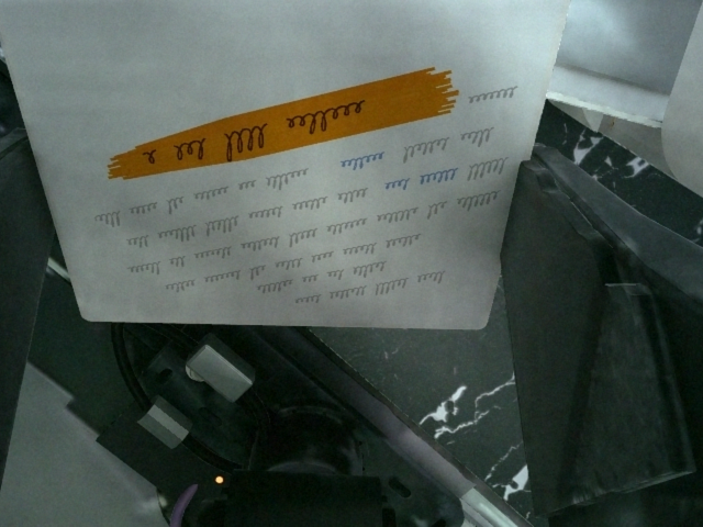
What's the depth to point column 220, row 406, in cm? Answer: Depth: 46.4 cm.
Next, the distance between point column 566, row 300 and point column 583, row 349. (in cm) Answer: It's about 0.9 cm.
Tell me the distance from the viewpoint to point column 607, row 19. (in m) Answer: Estimated at 0.326 m.
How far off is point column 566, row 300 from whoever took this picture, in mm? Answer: 109 mm.
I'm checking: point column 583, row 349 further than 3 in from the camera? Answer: Yep
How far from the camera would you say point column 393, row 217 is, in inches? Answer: Roughly 5.5 in.
